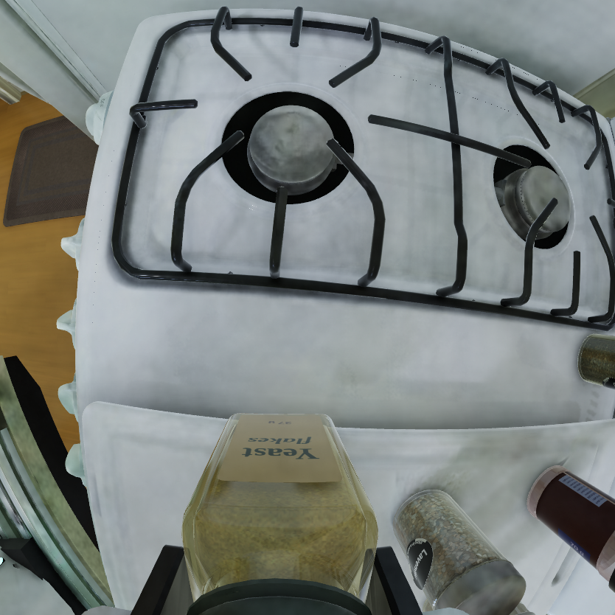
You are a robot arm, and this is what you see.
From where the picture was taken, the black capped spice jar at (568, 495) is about 15.4 cm away.
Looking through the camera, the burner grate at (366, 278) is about 19.8 cm away.
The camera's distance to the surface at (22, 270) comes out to 106.2 cm.
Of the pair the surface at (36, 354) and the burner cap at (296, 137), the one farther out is the surface at (36, 354).
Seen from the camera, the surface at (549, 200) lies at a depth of 24.2 cm.
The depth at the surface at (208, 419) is 17.5 cm.
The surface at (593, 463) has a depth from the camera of 19.7 cm.
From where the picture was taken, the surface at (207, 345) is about 21.0 cm away.
